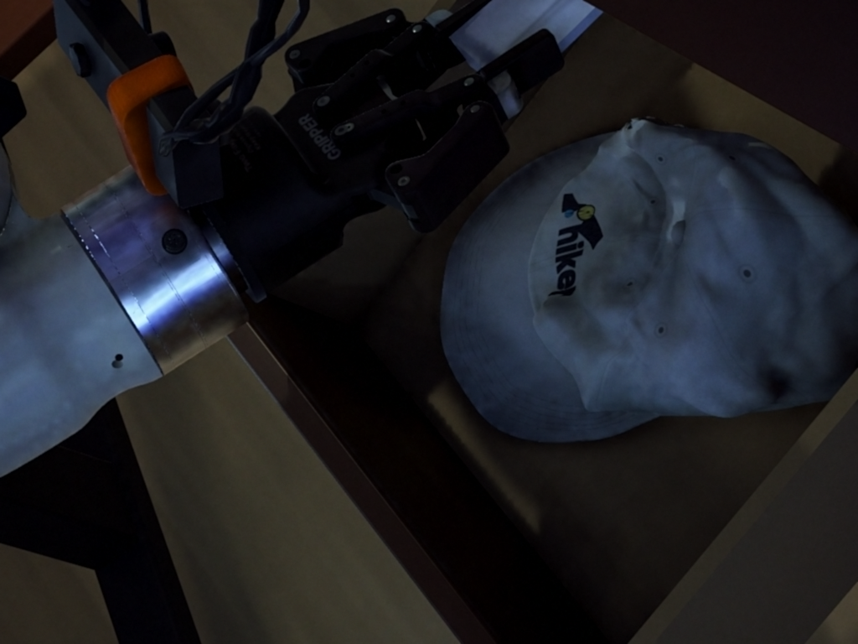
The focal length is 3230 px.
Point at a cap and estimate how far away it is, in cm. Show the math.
Location: (576, 299)
Edges: (624, 127), (671, 415)
Apparent span = √((671 − 624)² + (415 − 127)²) = 292 px
Actual span ≈ 14.2 cm
Distance = focal length × actual span ÷ apparent span = 3230 × 14.2 ÷ 292 = 157.1 cm
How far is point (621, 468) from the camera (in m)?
1.543
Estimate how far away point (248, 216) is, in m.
1.419
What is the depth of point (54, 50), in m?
3.413
